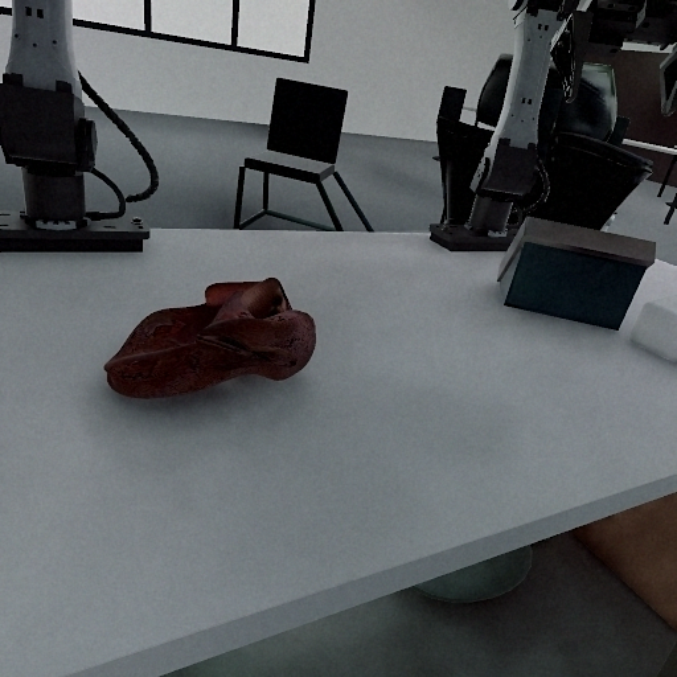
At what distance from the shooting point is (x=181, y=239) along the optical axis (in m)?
0.71

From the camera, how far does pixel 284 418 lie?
39.7 cm

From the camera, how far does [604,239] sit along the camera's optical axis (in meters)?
0.63

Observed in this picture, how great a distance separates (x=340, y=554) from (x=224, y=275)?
40.8 cm

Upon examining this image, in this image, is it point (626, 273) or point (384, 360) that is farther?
point (626, 273)

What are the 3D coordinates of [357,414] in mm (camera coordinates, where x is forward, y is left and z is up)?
(416, -15, -60)

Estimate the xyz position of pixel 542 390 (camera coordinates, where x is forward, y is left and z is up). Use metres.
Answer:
(0.499, -0.192, -0.049)

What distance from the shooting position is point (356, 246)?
815mm

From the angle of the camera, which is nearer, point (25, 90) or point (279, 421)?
point (279, 421)

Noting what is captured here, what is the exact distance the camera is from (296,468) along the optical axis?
0.35m

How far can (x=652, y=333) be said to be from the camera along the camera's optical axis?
0.62 meters

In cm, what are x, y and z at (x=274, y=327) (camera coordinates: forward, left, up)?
(38.2, 4.6, 0.8)

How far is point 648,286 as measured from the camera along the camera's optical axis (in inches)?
34.61

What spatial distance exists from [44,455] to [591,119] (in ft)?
4.31

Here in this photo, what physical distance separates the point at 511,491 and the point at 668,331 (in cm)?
37.0

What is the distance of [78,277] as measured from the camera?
55.9cm

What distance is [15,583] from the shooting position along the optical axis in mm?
249

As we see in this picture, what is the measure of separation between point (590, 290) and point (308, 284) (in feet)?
1.14

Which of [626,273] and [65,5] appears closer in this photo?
[65,5]

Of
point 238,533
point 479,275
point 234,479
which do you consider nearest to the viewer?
point 238,533

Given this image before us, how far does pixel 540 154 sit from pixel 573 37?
0.81 m

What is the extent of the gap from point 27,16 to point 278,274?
352 mm

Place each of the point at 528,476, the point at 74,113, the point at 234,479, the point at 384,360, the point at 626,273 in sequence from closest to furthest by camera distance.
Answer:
the point at 234,479 < the point at 528,476 < the point at 384,360 < the point at 74,113 < the point at 626,273
